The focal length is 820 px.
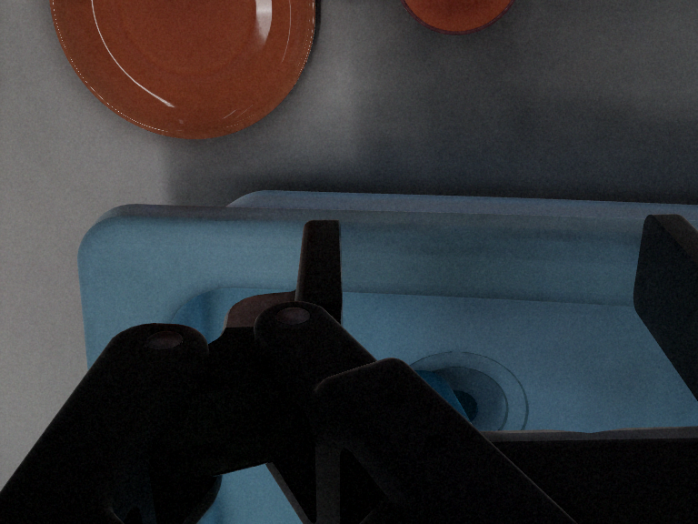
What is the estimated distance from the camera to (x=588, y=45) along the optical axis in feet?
1.013

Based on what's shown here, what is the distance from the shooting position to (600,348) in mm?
317

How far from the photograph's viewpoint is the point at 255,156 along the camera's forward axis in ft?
1.099

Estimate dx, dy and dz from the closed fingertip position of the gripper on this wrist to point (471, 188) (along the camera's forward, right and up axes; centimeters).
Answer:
(16.4, 2.1, 2.7)

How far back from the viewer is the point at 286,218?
0.246m

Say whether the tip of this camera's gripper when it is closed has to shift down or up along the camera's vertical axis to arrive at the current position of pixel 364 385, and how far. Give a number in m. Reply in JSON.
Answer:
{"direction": "down", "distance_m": 0.017}

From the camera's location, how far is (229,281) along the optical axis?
248 mm

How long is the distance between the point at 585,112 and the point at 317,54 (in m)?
0.107

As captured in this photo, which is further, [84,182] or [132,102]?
[84,182]

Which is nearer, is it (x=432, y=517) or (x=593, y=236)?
(x=432, y=517)

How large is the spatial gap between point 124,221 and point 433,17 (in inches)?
4.68

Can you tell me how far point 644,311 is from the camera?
165 millimetres

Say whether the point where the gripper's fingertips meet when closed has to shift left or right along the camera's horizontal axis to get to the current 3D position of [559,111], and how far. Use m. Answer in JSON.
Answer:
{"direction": "right", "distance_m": 0.054}

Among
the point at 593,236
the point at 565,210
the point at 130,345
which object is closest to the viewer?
the point at 130,345

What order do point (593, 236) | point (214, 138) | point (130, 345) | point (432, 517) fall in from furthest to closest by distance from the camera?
point (214, 138) → point (593, 236) → point (130, 345) → point (432, 517)

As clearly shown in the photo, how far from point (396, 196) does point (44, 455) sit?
24.9 centimetres

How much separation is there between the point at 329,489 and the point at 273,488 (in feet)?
0.860

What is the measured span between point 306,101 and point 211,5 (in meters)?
0.051

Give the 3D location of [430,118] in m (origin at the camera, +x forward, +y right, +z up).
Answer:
(0.324, 0.032, 0.057)

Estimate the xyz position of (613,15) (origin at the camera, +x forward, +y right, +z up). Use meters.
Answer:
(0.304, 0.098, 0.091)

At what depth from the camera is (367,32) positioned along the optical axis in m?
0.311

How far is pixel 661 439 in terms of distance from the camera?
0.320ft

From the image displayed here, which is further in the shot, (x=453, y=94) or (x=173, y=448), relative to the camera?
(x=453, y=94)

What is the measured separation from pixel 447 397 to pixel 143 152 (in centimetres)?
15.7

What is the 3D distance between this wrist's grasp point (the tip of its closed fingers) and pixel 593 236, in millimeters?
80

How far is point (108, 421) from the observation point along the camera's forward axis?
0.099m

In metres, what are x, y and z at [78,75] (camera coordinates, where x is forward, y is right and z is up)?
(0.314, -0.104, 0.071)
